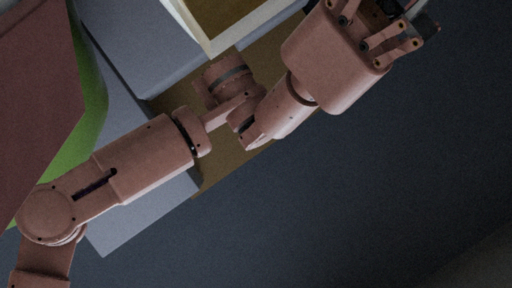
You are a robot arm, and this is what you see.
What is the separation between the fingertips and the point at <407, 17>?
448 mm
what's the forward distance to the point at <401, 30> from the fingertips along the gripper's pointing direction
423 mm
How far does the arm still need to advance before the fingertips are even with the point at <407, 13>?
423 mm
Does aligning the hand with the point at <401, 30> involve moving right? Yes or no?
yes
